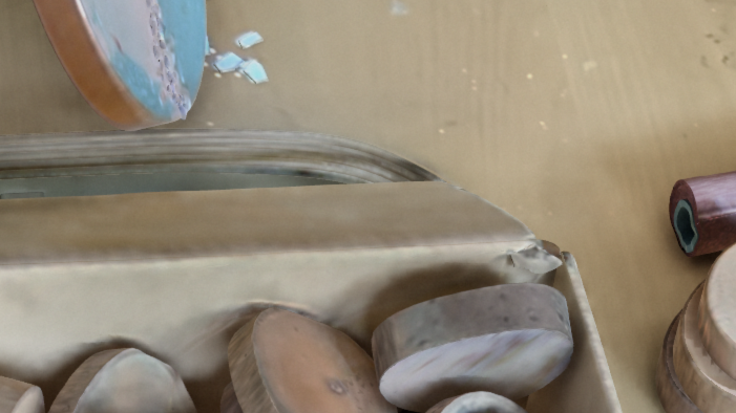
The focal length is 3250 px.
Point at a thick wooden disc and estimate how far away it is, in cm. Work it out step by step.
Pixel: (481, 337)
Edges: (374, 363), (571, 332)
Size in pixels = √((571 − 374)² + (363 − 332)²) = 199 px
Physical size ≈ 7.1 cm
Depth = focal length × physical size / size in pixels = 3250 × 7.1 / 199 = 116.0 cm
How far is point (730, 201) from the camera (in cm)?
126.8
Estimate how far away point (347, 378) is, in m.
1.182
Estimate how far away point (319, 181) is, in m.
1.434
